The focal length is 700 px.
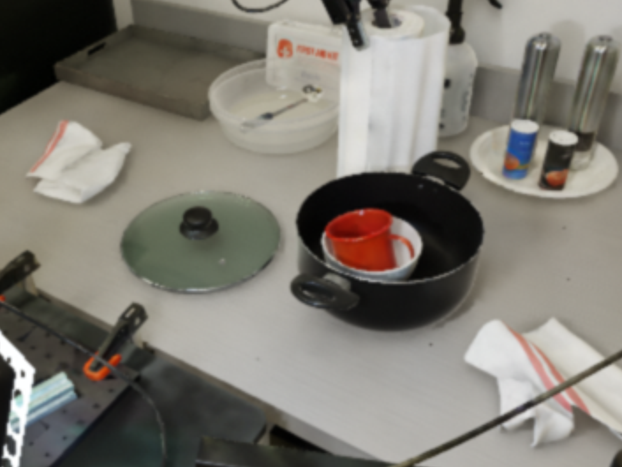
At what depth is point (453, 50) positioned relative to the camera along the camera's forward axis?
4.089ft

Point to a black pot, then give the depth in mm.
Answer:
[432,300], 883 mm

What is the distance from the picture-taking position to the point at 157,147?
130.7cm

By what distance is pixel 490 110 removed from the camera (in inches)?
53.75

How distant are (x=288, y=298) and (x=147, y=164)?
439 mm

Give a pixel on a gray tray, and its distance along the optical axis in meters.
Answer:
(125, 62), 1.595 meters

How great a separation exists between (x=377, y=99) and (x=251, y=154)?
31.9 cm

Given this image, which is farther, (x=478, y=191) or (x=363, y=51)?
(x=478, y=191)

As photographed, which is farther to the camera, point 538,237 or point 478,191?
point 478,191

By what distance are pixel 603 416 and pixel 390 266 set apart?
1.006 feet

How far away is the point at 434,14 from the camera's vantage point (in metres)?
1.073

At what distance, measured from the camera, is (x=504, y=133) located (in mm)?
1308

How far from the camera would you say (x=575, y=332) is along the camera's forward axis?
0.941m

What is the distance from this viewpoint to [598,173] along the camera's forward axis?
122.0 centimetres

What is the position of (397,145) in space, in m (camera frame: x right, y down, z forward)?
(0.127, -0.132, 1.085)

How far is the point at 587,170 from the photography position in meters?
1.235

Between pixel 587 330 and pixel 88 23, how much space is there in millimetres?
1293

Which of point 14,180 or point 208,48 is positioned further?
point 208,48

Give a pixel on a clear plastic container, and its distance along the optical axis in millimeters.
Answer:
(321, 129), 1270 millimeters

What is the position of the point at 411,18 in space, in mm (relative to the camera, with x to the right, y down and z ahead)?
(140, -306, 1039)
